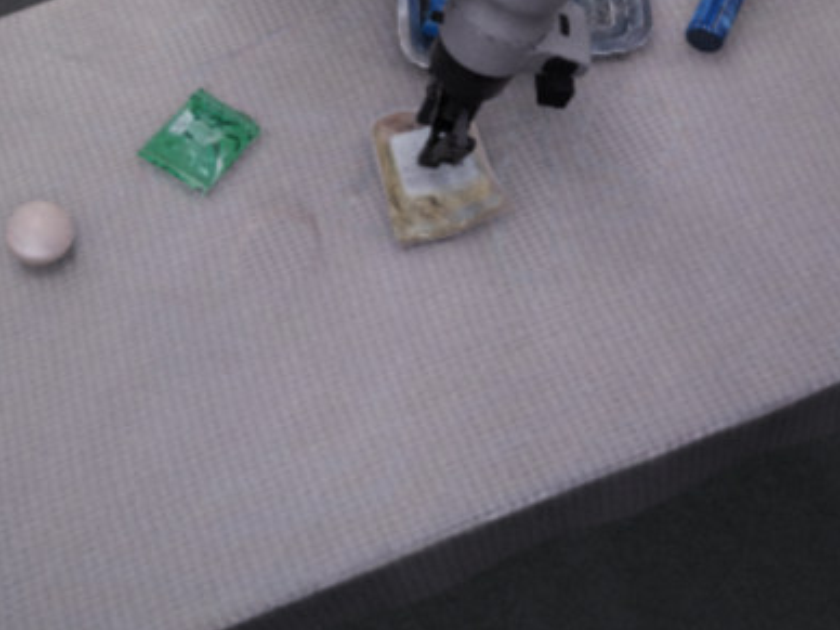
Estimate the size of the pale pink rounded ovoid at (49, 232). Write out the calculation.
Actual span ≈ 6.2 cm
Opposite edges: (7, 232), (73, 232)
Span in the image = 73 − 7 = 66 px
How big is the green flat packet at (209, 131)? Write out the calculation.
Actual span ≈ 9.3 cm
Opposite edges: (171, 172), (231, 108)
Span in the image = √((231 − 171)² + (172 − 108)²) = 88 px
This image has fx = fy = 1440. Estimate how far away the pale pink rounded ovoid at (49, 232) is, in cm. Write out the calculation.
Depth = focal length × actual span / span in the image = 1440 × 6.2 / 66 = 135.3 cm
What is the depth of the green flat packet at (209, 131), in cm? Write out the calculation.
Depth = focal length × actual span / span in the image = 1440 × 9.3 / 88 = 152.2 cm
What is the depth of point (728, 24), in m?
1.439
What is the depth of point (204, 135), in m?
1.455
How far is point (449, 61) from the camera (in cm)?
122.2
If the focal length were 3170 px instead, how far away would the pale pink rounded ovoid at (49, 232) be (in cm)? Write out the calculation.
Depth = focal length × actual span / span in the image = 3170 × 6.2 / 66 = 297.8 cm
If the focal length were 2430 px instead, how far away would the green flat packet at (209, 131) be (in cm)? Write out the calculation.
Depth = focal length × actual span / span in the image = 2430 × 9.3 / 88 = 256.8 cm
